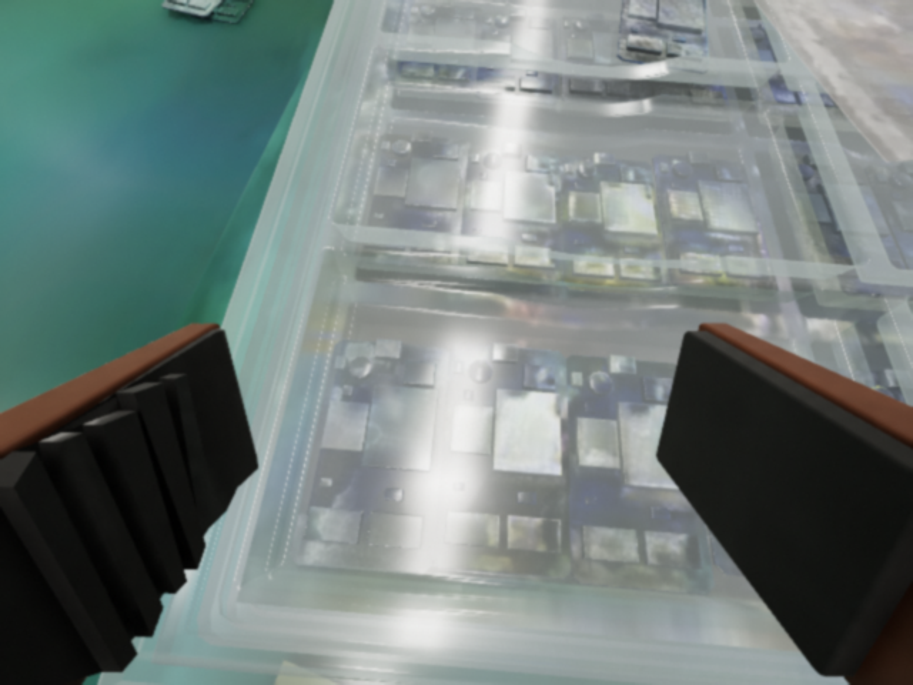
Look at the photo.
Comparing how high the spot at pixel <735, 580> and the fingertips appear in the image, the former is lower.
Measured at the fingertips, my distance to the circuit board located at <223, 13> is 35 cm.
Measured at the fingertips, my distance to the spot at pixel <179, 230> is 21 cm.
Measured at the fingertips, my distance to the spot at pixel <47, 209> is 27 cm.
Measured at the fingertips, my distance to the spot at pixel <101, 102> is 32 cm.
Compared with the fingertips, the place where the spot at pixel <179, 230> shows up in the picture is higher.
